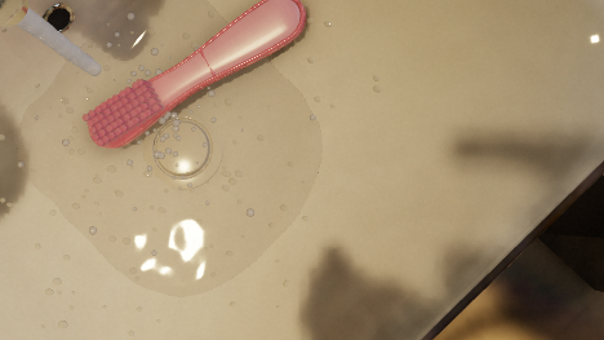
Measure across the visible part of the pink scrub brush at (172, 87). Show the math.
Physical size: about 16.9 cm
Endpoints: (92, 138), (303, 4)
Size in pixels = sqrt((303 - 92)^2 + (138 - 4)^2) = 250 px
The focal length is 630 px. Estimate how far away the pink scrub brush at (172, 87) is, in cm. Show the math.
Depth = focal length * physical size / size in pixels = 630 * 16.9 / 250 = 42.6 cm
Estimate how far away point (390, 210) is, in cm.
39.0
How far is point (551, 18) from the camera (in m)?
0.346
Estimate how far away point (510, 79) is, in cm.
36.2
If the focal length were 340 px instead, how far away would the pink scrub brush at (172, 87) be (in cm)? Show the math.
Depth = focal length * physical size / size in pixels = 340 * 16.9 / 250 = 23.0 cm
